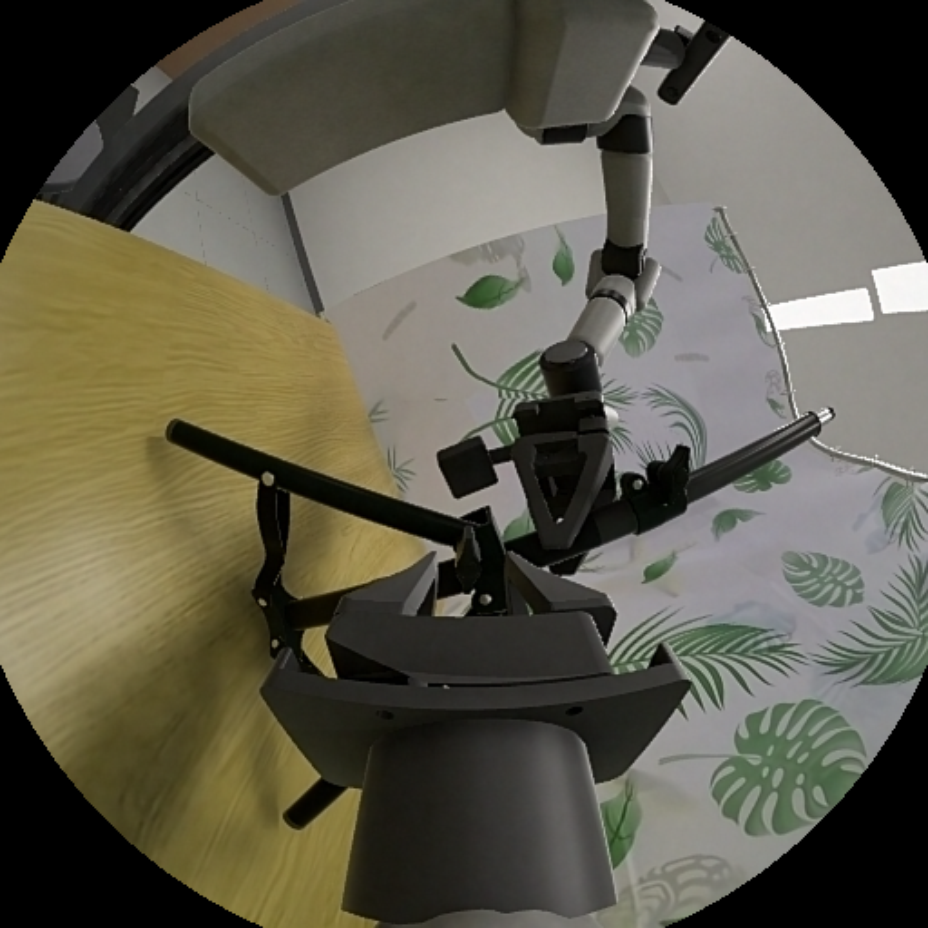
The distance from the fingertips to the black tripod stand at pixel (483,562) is 23 mm.
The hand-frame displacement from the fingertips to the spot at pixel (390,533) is 123 mm left, 184 mm down and 347 mm forward.
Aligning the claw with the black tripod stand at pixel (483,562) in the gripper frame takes 7 mm right and 13 mm down.
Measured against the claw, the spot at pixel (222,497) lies left.
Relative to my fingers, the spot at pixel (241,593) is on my left.
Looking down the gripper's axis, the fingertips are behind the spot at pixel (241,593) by 28 mm.
